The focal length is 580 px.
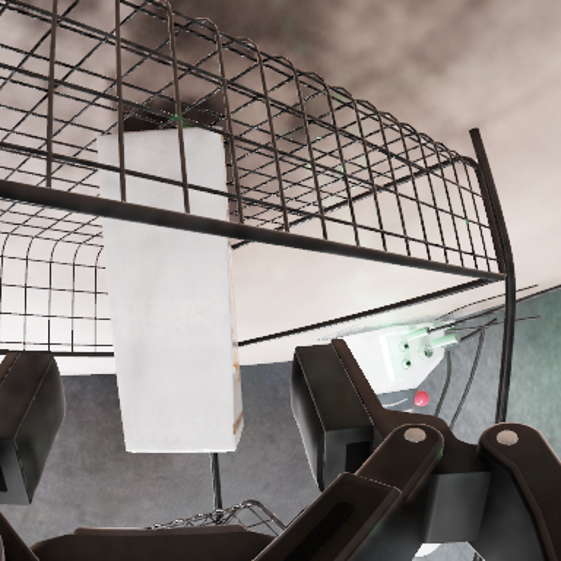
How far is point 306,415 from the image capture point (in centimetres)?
13.7

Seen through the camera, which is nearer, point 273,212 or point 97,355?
point 97,355

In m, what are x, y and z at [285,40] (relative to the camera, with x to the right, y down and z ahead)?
(0.002, -0.065, 0.148)

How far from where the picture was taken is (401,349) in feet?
3.112

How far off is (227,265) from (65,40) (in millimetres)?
75

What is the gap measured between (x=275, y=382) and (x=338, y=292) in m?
1.132

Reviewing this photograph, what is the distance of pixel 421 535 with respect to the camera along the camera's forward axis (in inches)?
4.38

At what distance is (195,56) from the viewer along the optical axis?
0.492ft

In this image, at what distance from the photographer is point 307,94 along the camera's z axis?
0.589ft

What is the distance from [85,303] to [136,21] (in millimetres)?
388

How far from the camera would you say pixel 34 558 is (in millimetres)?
73

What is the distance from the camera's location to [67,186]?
0.228 meters

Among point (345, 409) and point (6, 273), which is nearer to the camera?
point (345, 409)

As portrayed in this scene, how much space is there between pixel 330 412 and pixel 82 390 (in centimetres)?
149.9

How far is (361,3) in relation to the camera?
5.33 inches

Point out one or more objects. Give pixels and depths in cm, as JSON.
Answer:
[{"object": "white food box", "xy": [162, 307], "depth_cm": 15.2}, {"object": "black wire shelf", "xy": [19, 192], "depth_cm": 6.8}]

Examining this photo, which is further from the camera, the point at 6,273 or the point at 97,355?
the point at 6,273

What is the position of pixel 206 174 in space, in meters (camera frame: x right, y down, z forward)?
(-0.021, -0.030, 0.162)
